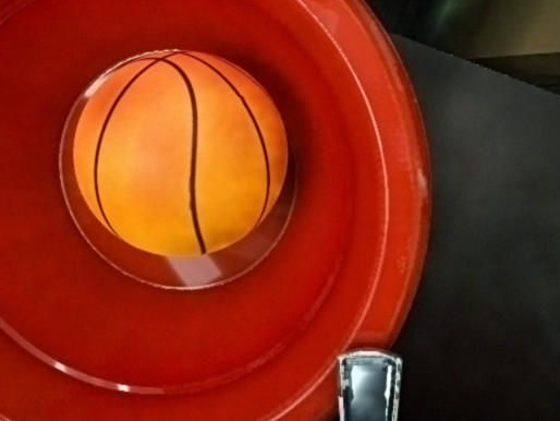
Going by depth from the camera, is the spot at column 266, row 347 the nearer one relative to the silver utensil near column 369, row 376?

No

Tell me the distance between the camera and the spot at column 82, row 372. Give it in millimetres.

Depth: 164 millimetres.

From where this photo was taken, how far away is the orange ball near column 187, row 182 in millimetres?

113 millimetres.

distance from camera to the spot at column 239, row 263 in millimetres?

182 millimetres, roughly.

